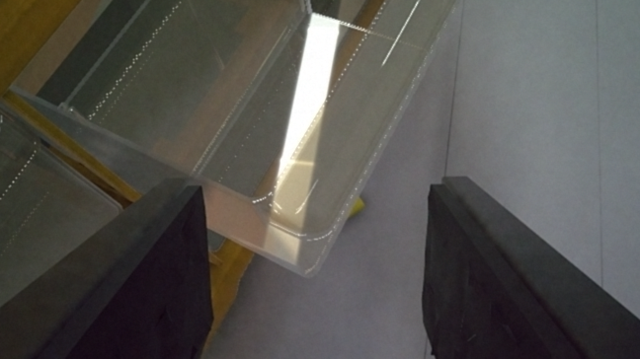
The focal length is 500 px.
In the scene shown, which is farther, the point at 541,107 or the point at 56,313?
the point at 541,107

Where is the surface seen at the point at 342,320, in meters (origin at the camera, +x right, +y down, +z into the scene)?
(0.013, 0.082, 0.294)

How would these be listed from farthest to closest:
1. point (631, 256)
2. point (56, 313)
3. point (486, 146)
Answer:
point (486, 146) > point (631, 256) > point (56, 313)

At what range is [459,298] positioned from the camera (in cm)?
5.8

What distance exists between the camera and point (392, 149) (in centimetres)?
33.5

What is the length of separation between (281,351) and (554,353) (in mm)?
274

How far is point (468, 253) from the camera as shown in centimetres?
5.5

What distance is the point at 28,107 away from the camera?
14.3 centimetres

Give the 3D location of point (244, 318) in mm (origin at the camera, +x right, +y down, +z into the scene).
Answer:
(-45, 84, 303)

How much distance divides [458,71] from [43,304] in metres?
0.34

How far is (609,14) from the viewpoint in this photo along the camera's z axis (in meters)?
0.35

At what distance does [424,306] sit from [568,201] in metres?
0.26

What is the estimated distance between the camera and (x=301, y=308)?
0.30m

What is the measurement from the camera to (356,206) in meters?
0.31

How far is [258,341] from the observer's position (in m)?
0.30

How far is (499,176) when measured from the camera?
316 millimetres

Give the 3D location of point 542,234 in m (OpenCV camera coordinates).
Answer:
(0.132, 0.033, 0.297)

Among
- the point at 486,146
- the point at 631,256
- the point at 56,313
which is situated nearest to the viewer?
the point at 56,313

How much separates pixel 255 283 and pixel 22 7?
215 mm

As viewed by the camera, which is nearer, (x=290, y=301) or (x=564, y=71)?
(x=290, y=301)

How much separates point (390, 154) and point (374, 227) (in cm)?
5.2

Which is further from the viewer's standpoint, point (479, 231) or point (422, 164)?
point (422, 164)
